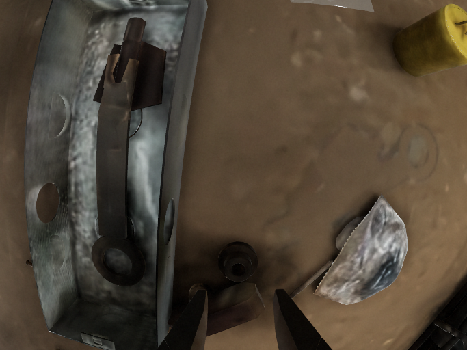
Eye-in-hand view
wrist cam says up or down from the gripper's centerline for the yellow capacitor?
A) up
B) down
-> A)
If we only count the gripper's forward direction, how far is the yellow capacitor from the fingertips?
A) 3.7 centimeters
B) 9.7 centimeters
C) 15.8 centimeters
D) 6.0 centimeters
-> A)
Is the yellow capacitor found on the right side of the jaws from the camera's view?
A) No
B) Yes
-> B)
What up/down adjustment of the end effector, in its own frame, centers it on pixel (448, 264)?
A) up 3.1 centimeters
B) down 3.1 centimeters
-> B)
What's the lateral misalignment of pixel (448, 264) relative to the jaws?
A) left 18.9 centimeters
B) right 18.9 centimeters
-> B)
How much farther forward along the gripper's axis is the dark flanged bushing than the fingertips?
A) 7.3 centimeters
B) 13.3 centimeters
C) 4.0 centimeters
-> C)
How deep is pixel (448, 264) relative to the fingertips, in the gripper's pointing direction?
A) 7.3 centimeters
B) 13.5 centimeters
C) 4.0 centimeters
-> C)
